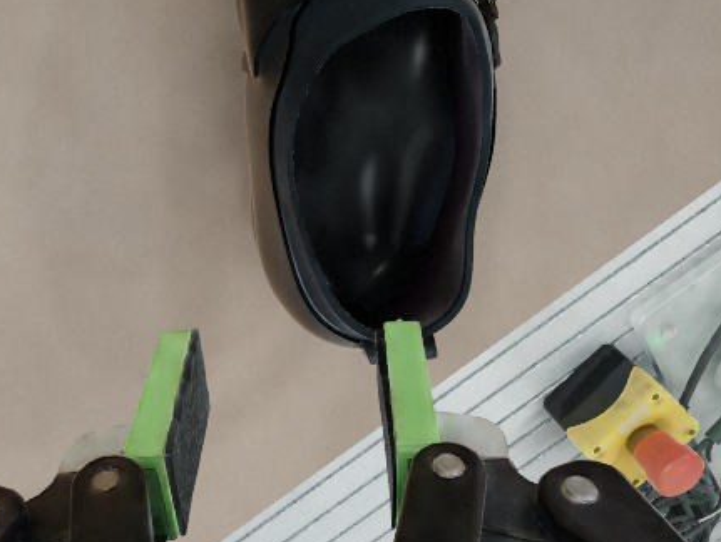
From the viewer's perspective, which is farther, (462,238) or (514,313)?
(514,313)

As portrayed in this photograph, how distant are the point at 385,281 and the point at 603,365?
352mm

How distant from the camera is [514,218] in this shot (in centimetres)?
34.2

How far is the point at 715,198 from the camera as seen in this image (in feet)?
1.825

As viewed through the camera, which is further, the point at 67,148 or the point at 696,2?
the point at 696,2

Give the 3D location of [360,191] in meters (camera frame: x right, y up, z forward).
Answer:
(0.000, 0.029, 0.270)

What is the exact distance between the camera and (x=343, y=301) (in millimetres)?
276

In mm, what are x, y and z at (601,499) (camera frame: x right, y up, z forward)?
(35, -33, 108)

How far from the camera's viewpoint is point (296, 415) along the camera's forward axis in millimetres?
351

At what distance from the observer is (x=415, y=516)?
10.5 centimetres

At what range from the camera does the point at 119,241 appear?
0.927 feet

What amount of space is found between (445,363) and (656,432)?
254 millimetres

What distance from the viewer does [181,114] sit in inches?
10.61

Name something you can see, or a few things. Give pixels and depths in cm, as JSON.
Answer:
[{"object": "emergency stop button", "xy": [624, 395], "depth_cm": 54.8}]

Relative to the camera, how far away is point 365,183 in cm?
26.9

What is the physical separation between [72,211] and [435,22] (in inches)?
5.92

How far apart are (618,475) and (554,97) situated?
0.238m
